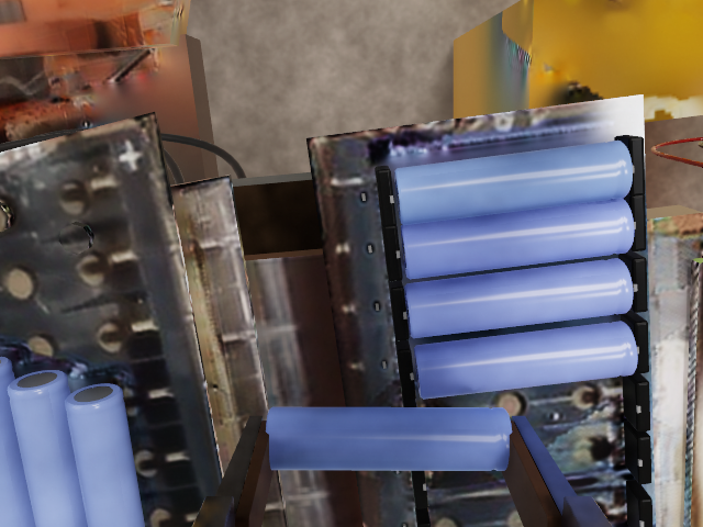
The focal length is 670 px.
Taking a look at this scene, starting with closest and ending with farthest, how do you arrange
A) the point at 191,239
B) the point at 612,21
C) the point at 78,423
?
the point at 78,423 < the point at 191,239 < the point at 612,21

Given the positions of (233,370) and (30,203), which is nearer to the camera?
(30,203)

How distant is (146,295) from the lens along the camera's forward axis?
0.227 metres

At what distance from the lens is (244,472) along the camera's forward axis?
0.533 feet

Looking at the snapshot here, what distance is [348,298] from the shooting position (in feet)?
0.722

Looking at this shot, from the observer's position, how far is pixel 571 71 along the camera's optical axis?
0.527m

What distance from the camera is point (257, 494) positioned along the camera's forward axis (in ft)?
0.523

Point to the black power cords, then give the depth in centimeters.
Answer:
[222, 152], 48.5 centimeters

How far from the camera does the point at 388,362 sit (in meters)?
0.225

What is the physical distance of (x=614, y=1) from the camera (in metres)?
0.509

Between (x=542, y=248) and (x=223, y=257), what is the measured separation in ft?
0.372

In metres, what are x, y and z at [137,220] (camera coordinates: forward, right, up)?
(0.221, -0.071, 0.014)

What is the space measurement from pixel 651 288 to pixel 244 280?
14.9 centimetres

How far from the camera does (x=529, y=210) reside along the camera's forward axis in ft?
0.660

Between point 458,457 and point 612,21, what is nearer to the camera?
point 458,457

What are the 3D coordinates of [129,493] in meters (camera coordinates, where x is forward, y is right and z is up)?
(0.230, -0.077, -0.079)

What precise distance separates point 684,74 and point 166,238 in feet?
1.516
